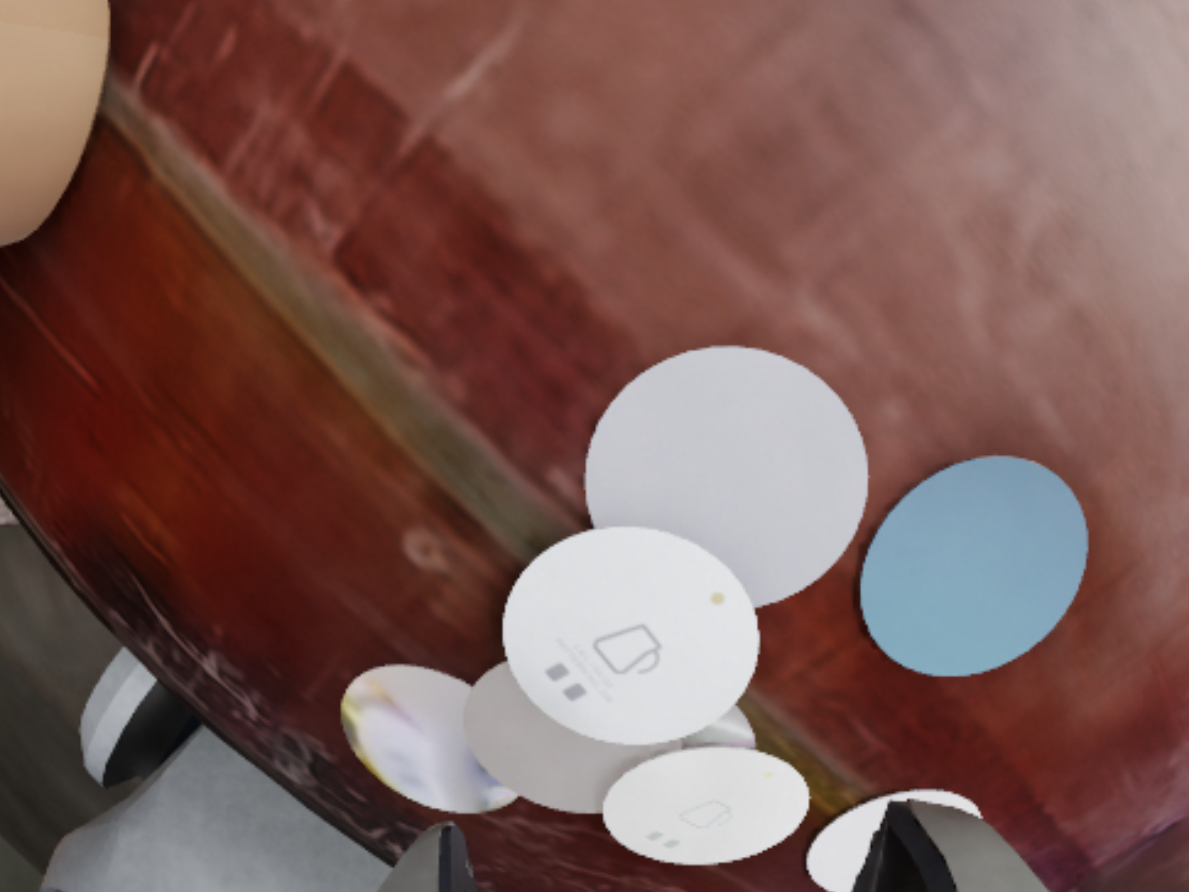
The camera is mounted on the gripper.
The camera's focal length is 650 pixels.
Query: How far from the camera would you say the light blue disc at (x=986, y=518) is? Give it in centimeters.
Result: 11.8 centimeters
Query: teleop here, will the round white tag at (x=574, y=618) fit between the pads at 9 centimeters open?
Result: yes
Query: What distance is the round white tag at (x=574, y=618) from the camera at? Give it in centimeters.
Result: 12.7 centimeters
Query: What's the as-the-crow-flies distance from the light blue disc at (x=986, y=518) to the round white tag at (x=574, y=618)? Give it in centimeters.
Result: 8.4 centimeters
